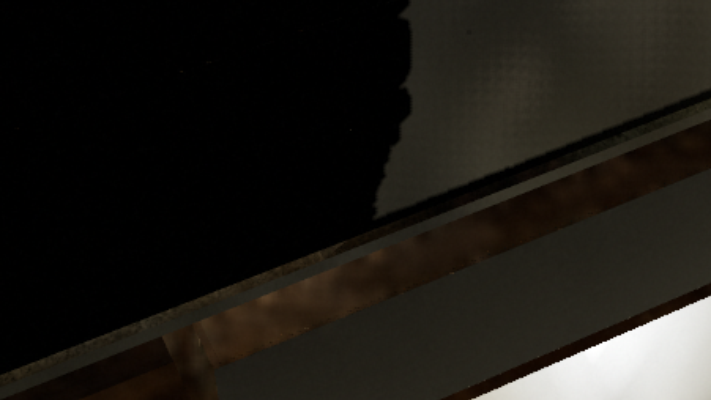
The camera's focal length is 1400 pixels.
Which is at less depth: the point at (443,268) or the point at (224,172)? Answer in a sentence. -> Out of the point at (443,268) and the point at (224,172), closest to the camera is the point at (224,172).
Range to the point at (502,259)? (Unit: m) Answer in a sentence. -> Relative to the camera, the point at (502,259) sits at a depth of 2.88 m.
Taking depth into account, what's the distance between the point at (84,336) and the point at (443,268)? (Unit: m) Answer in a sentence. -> In the real scene, the point at (84,336) and the point at (443,268) are separated by 0.77 m, point to point.
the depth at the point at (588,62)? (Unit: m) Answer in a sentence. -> The picture puts the point at (588,62) at a depth of 2.52 m.
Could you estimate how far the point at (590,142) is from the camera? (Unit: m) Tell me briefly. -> The point at (590,142) is at a depth of 2.72 m.
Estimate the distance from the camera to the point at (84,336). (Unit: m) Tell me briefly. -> The point at (84,336) sits 2.44 m from the camera.
